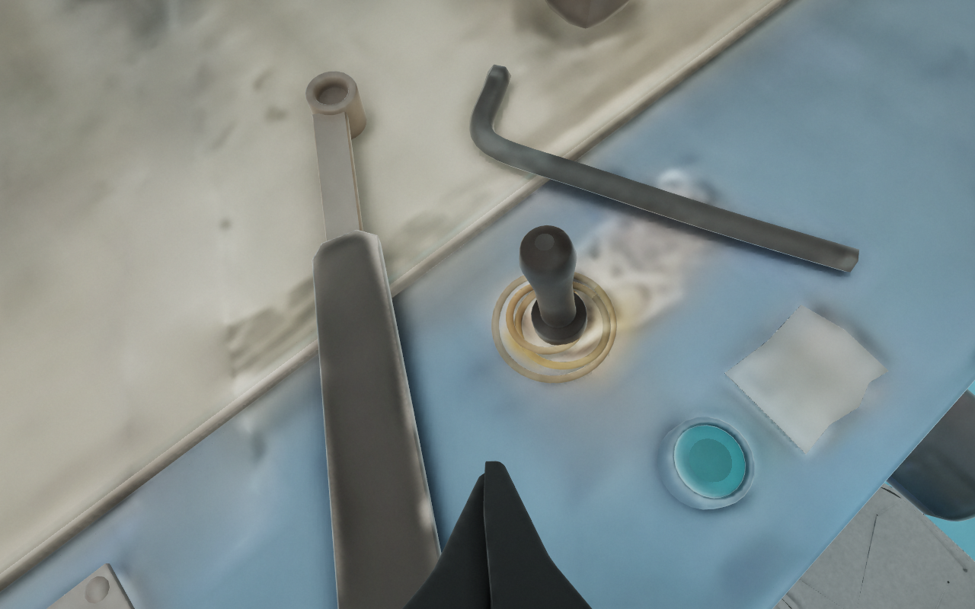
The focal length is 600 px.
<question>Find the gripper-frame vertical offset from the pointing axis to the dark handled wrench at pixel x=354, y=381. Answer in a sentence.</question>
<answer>The gripper's vertical error to the dark handled wrench at pixel x=354, y=381, expressed in its own frame, is 33 millimeters down.</answer>
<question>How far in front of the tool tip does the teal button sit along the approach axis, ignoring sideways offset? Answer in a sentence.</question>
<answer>The forward distance from the fingertips along the tool axis to the teal button is 70 millimeters.</answer>
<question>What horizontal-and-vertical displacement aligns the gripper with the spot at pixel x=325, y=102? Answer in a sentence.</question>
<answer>To face the spot at pixel x=325, y=102 head-on, the hand should translate 69 millimeters to the left and 44 millimeters up.</answer>
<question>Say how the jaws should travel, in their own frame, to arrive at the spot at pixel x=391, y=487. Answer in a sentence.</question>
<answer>The hand-frame displacement from the fingertips to the spot at pixel x=391, y=487 is 32 millimeters to the left, 57 millimeters down and 59 millimeters forward.</answer>
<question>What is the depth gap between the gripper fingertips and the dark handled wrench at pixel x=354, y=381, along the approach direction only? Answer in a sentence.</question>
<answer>Counting only the direction the gripper points, the dark handled wrench is ahead of the jaw tips by 83 millimeters.</answer>
